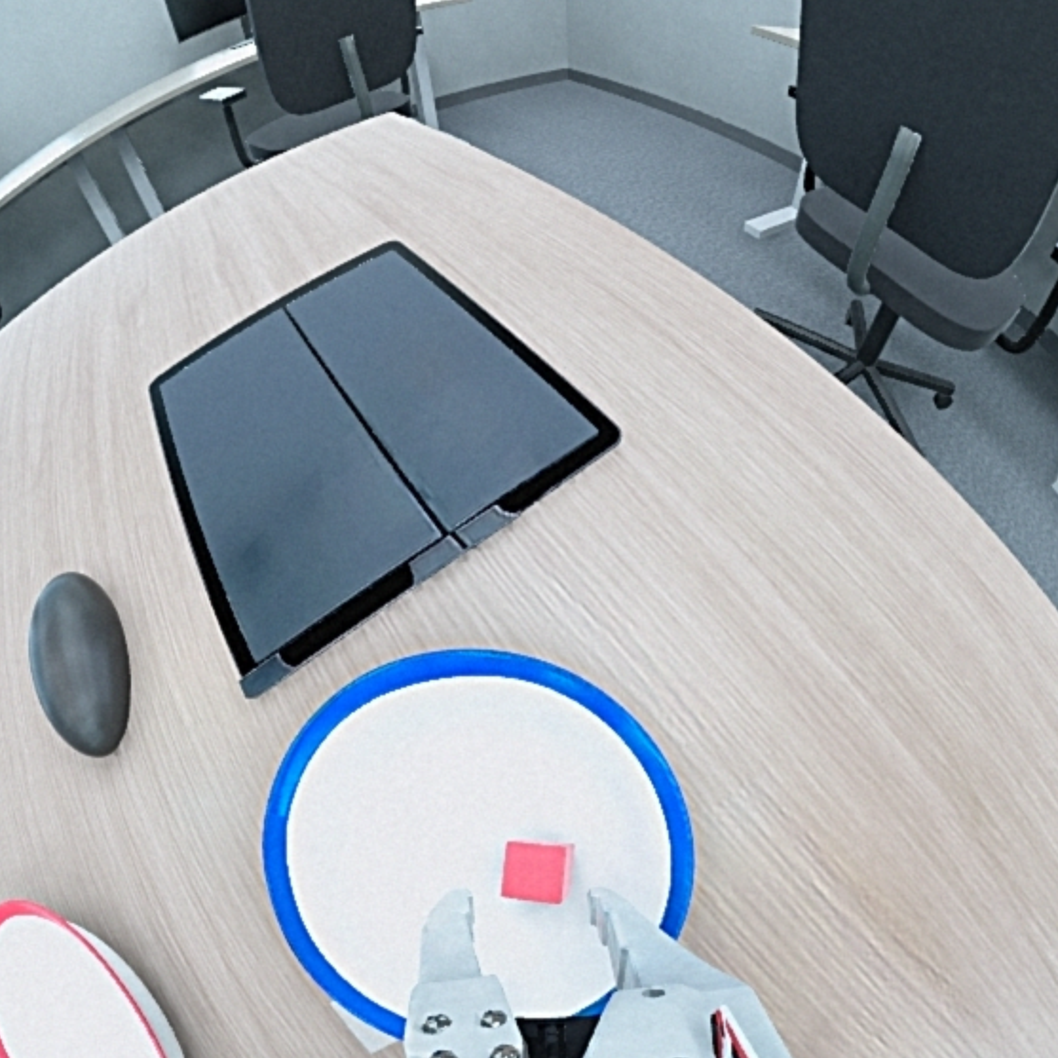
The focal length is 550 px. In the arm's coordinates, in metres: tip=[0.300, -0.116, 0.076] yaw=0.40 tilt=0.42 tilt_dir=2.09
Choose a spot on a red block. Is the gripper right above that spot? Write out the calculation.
Red block: at (530, 863)
Spot straight below the gripper: (537, 891)
Gap right in the picture ≈ -0.002 m
Gap up in the picture ≈ 0.010 m
Picture right, in the arm's axes = (cos(yaw), sin(yaw)) = (cos(0.40), sin(0.40)) = (0.921, 0.389)
Picture up, in the arm's axes = (-sin(yaw), cos(yaw)) = (-0.389, 0.921)
Move = gap right × picture right + gap up × picture up = -0.002 × (0.921, 0.389) + 0.010 × (-0.389, 0.921) = (-0.006, 0.008) m
New position = tip + move = (0.300, -0.116) + (-0.006, 0.008) = (0.294, -0.108) m
Distance to move = √((-0.006)² + 0.008²) = 0.010 m
Lined up (within 0.02 m)? 0.010 < 0.02, so yes
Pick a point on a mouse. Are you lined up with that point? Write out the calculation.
Mouse: at (86, 661)
Spot straight below the gripper: (537, 891)
Gap right in the picture ≈ -0.209 m
Gap up in the picture ≈ 0.068 m
Picture right, in the arm's axes = (cos(yaw), sin(yaw)) = (cos(0.40), sin(0.40)) = (0.921, 0.389)
Picture up, in the arm's axes = (-sin(yaw), cos(yaw)) = (-0.389, 0.921)
Move = gap right × picture right + gap up × picture up = -0.209 × (0.921, 0.389) + 0.068 × (-0.389, 0.921) = (-0.219, -0.019) m
New position = tip + move = (0.300, -0.116) + (-0.219, -0.019) = (0.081, -0.135) m
Distance to move = √((-0.219)² + (-0.019)²) = 0.220 m
Lined up (within 0.02 m)? 0.220 ≥ 0.02, so no
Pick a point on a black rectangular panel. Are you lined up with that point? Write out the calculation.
Black rectangular panel: at (337, 375)
Spot straight below the gripper: (537, 891)
Gap right in the picture ≈ -0.113 m
Gap up in the picture ≈ 0.248 m
Picture right, in the arm's axes = (cos(yaw), sin(yaw)) = (cos(0.40), sin(0.40)) = (0.921, 0.389)
Picture up, in the arm's axes = (-sin(yaw), cos(yaw)) = (-0.389, 0.921)
Move = gap right × picture right + gap up × picture up = -0.113 × (0.921, 0.389) + 0.248 × (-0.389, 0.921) = (-0.201, 0.184) m
New position = tip + move = (0.300, -0.116) + (-0.201, 0.184) = (0.099, 0.068) m
Distance to move = √((-0.201)² + 0.184²) = 0.273 m
Lined up (within 0.02 m)? 0.273 ≥ 0.02, so no
